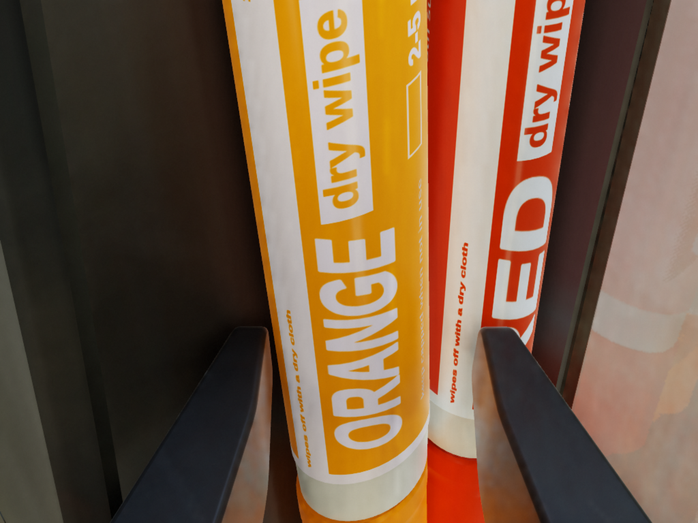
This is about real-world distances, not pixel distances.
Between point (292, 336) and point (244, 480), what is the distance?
17 millimetres

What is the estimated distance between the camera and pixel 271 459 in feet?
0.402

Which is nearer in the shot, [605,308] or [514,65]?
[514,65]

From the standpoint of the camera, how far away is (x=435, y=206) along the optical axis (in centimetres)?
10.1

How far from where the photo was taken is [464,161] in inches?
3.73

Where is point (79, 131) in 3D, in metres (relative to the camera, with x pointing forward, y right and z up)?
(0.080, -0.027, 0.013)

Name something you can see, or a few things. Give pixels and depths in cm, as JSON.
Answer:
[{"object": "orange marker", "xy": [367, 188], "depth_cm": 8.2}]

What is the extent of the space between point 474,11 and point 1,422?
0.766 m

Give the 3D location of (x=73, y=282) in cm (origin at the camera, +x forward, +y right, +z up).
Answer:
(7.0, -2.4, -0.2)

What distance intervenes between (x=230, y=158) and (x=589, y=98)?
5.2cm

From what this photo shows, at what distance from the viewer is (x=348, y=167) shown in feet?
0.262

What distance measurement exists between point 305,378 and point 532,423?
0.027 m

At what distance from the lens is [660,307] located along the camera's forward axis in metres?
0.117

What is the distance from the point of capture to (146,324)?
96 millimetres

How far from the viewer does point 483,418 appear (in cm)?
9.7

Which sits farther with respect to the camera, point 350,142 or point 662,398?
point 662,398

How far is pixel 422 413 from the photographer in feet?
0.354
